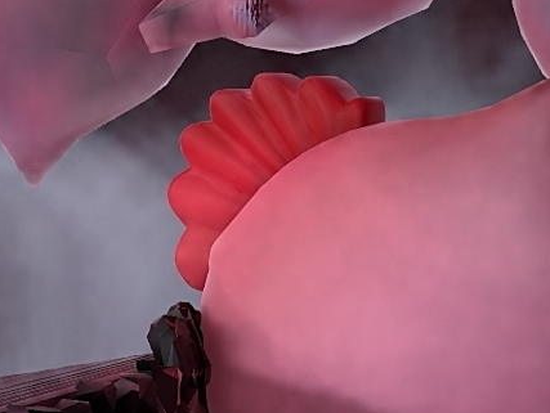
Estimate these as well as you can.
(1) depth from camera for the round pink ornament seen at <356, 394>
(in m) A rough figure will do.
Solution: 0.08
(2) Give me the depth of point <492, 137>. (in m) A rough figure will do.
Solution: 0.08
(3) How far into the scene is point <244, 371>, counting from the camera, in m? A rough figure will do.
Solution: 0.08
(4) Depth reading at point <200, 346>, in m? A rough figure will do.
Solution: 0.09
